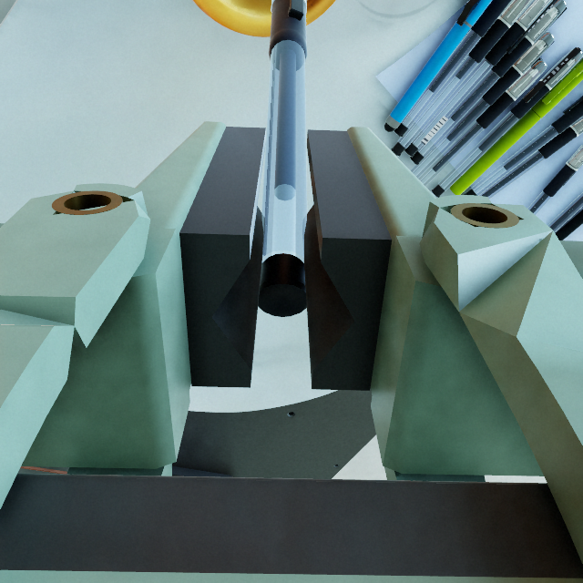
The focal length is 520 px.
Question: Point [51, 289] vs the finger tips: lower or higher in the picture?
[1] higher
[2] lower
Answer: [2] lower

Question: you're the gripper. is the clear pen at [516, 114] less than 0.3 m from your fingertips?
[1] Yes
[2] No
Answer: [2] No

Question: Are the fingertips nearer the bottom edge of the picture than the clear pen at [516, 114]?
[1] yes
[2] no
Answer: [1] yes

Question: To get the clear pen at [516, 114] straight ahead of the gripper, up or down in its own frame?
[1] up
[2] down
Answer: [2] down

